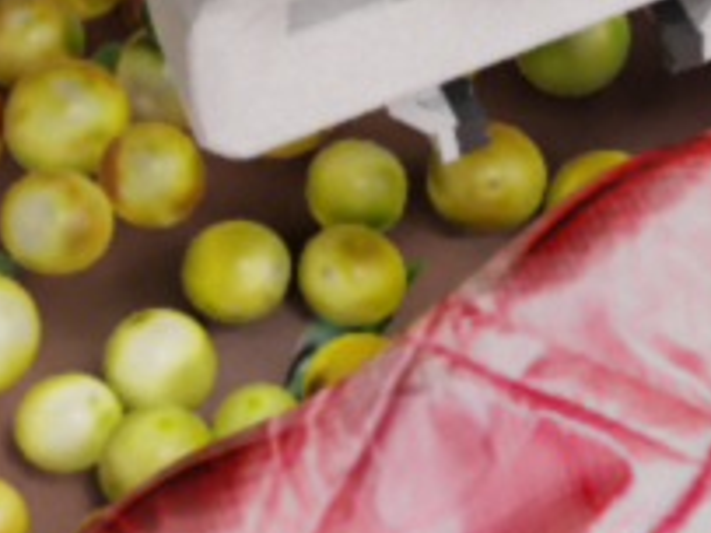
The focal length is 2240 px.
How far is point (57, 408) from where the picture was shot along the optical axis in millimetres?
700

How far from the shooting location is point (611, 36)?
2.512 ft

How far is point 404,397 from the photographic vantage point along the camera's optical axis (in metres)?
0.61

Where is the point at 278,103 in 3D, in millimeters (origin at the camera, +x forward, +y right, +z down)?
(550, -18, -40)

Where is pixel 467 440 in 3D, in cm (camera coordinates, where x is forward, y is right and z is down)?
(60.3, 3.0, 4.6)

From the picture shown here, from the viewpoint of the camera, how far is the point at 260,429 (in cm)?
61.4

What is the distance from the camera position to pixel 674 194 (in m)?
0.65

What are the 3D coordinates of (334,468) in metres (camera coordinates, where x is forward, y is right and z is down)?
(0.605, -0.005, 0.054)

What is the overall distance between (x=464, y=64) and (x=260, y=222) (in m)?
0.22

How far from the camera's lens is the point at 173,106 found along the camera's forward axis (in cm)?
77.4

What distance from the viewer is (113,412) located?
70.9cm

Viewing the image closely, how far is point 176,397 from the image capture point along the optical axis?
2.326ft

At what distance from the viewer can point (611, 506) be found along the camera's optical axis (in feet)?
1.91

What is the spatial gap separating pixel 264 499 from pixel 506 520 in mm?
64
